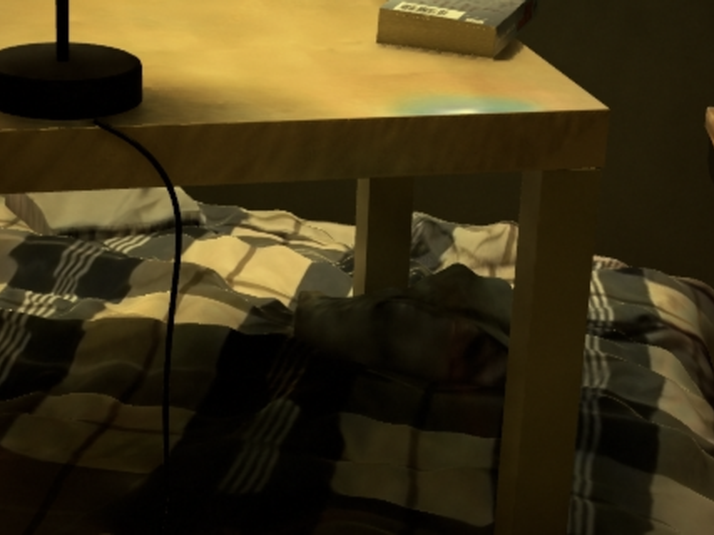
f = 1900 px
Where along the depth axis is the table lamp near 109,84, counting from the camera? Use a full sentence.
Looking through the camera, the table lamp near 109,84 is about 141cm away.
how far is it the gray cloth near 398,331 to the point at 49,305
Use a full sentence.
The distance from the gray cloth near 398,331 to the point at 49,305 is 43cm.
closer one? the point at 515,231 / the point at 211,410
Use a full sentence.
Between the point at 515,231 and the point at 211,410, the lens is nearest to the point at 211,410.
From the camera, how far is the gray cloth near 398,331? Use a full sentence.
The gray cloth near 398,331 appears at a camera distance of 195cm.
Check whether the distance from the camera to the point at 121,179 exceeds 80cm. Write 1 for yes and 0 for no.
1
